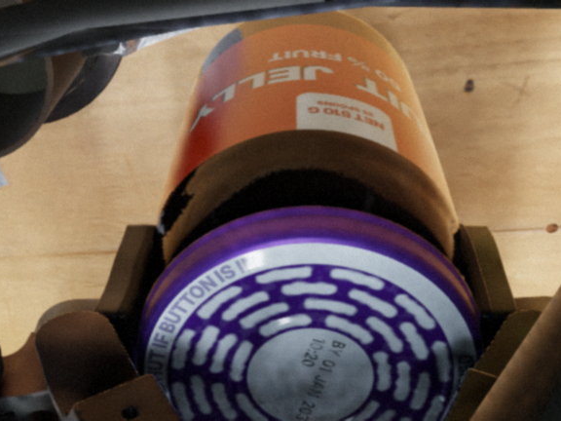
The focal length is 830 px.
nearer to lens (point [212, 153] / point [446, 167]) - Point [212, 153]
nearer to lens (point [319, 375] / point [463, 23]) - Point [319, 375]
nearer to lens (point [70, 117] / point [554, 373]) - Point [554, 373]
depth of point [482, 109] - 15 inches
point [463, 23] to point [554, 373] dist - 14 inches
